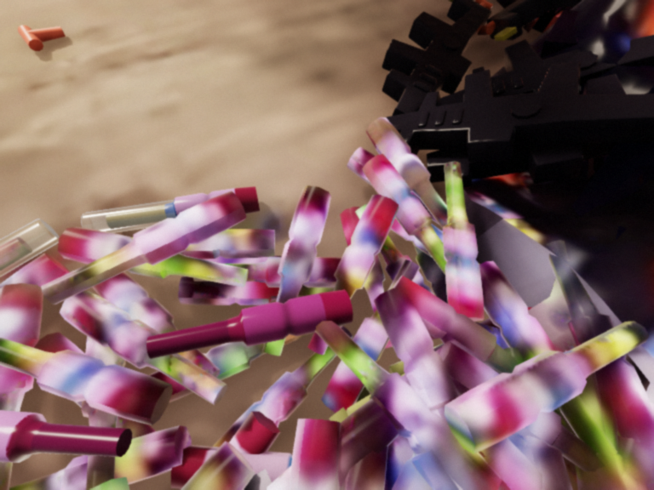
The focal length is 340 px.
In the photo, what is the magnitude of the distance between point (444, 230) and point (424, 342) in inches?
1.67

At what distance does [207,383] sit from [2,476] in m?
0.056

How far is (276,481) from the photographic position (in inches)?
3.03

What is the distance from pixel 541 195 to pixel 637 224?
3.6cm

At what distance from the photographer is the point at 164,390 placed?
90 mm

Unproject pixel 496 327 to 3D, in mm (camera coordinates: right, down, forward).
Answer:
(54, 26, 108)

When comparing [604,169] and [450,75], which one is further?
[450,75]

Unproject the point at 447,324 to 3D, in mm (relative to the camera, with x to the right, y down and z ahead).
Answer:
(34, 22, 95)

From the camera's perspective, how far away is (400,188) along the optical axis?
122 mm

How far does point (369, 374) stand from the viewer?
88mm

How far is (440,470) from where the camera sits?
75 millimetres

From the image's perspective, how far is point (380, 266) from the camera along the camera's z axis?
0.428 feet

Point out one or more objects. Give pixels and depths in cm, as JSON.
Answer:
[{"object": "multicoloured tube", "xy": [317, 198], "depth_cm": 11.3}]

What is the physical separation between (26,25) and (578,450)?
0.875 ft

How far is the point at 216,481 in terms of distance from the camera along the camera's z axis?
0.247ft

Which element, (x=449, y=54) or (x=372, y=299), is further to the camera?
(x=449, y=54)

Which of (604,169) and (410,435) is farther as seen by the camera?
(604,169)

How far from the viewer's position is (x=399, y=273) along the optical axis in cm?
11.9
